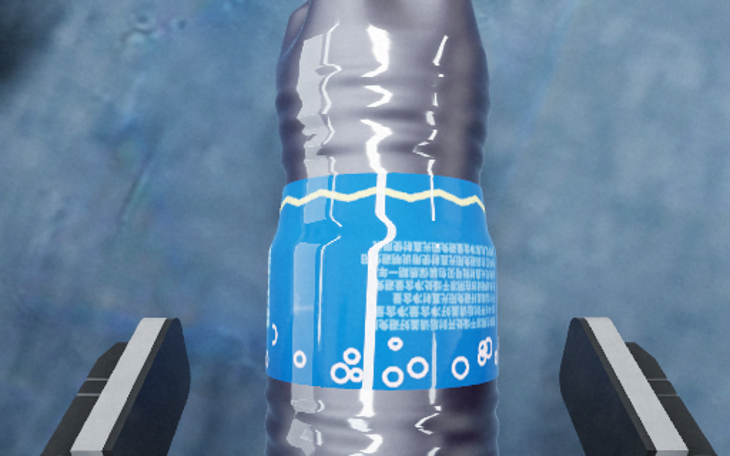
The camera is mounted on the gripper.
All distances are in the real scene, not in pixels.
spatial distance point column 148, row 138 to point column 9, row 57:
2.0 in
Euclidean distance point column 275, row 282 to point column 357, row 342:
1.0 in
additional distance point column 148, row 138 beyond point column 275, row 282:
1.8 in
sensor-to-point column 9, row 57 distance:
7.0 in
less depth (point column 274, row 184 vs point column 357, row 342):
point column 357, row 342
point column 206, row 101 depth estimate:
6.9 in
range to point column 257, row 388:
6.6 in
